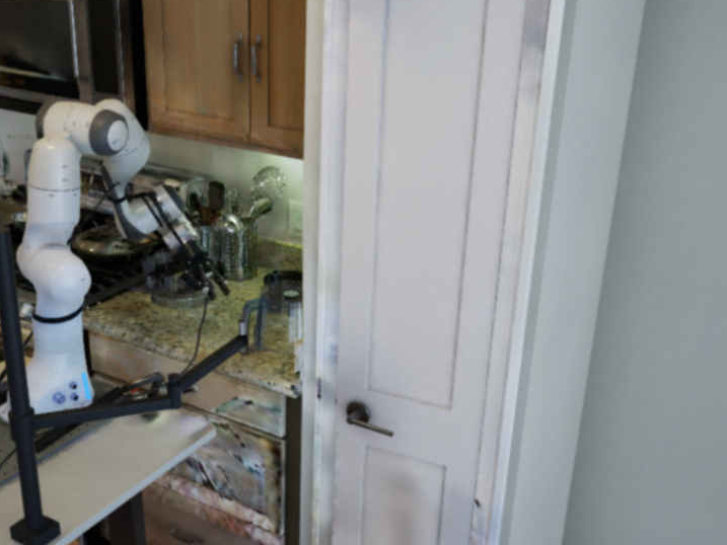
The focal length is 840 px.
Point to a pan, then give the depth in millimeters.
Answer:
(116, 263), 2674 millimeters

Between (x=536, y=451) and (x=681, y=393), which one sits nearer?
(x=536, y=451)

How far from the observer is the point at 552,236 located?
173.1 centimetres

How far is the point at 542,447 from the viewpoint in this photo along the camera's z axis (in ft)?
6.854

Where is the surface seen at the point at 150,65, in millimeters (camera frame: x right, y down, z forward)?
(-621, -605, 2444)

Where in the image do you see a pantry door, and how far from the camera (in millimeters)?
(434, 120), 1723 millimeters

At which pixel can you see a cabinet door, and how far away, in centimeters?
(185, 89), 242.0 centimeters

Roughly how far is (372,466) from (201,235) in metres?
1.008

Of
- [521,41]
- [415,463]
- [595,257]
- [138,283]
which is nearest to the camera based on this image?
[521,41]

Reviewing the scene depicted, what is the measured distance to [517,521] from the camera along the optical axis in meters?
2.008

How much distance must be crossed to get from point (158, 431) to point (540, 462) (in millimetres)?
938

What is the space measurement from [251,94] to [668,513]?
168.3 centimetres

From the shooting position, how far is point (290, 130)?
2282 millimetres

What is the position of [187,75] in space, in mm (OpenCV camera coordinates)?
(-505, -565, 2401)

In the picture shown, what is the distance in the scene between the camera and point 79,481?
5.768 ft

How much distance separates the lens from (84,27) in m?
2.426

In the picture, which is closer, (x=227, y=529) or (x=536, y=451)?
(x=536, y=451)

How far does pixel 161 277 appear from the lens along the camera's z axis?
2.249m

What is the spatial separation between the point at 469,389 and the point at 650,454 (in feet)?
2.712

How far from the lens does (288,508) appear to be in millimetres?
2284
